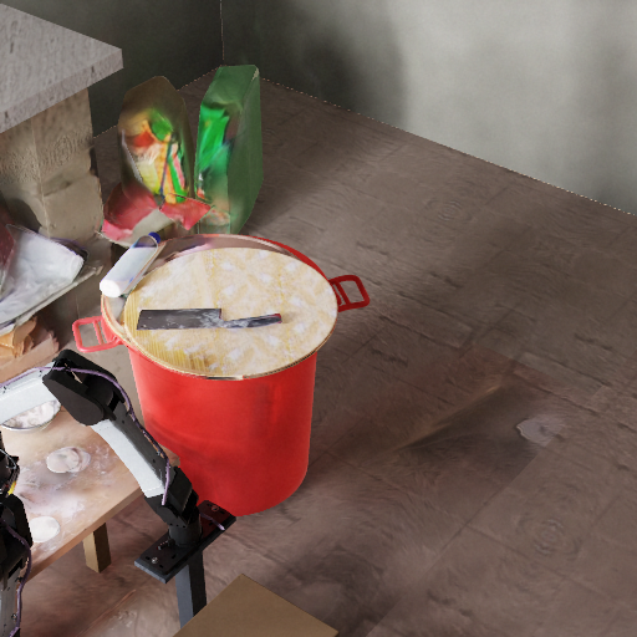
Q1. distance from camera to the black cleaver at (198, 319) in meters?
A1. It's about 2.9 m away.

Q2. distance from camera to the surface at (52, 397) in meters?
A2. It's about 2.6 m away.

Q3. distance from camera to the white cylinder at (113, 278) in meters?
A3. It's about 3.0 m away.

